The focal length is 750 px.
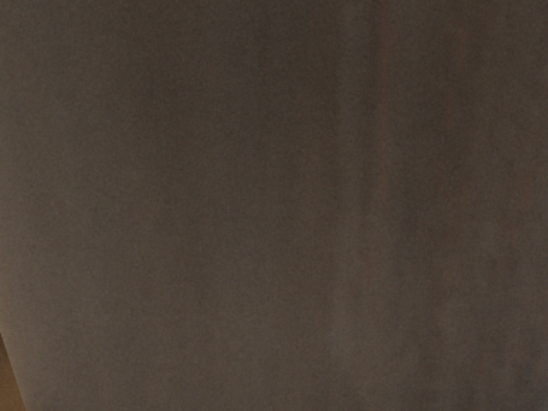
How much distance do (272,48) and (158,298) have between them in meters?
0.02

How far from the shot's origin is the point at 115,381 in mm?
61

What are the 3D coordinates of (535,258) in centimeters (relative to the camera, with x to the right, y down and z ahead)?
(2.0, 0.4, 5.5)

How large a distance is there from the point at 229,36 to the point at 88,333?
0.094 feet

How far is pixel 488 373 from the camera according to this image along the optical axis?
0.06m

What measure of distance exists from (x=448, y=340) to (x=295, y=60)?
26mm

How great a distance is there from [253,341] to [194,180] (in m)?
0.01

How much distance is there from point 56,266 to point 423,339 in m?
0.03

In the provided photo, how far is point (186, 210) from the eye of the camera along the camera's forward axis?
0.05m

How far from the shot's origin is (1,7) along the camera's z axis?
0.149 ft

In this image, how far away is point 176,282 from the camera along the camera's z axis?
0.171 feet

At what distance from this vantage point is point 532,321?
2.35 inches

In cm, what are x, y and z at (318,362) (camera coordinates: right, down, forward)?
(0.3, 1.2, 5.5)

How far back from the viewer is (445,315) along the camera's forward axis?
0.05 meters

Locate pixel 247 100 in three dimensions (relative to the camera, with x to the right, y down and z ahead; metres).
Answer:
(-0.001, -0.006, 0.043)

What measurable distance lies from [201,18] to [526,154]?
0.02 meters

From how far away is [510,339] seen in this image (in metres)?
0.06

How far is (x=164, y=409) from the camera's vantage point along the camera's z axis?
6.0 centimetres
